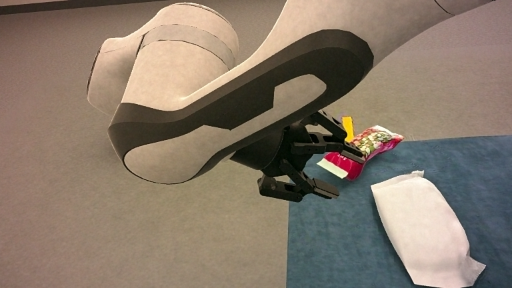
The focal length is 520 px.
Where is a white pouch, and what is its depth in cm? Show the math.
Location: (413, 210)
Edges: (396, 250), (455, 215)
Apparent span = √((455 − 396)² + (250 − 215)²) = 69 px
True span ≈ 10.4 cm
Distance = focal length × true span ÷ apparent span = 520 × 10.4 ÷ 69 = 78.4 cm
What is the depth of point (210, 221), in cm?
203.8
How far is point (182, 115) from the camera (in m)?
0.42
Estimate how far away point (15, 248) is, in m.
2.03
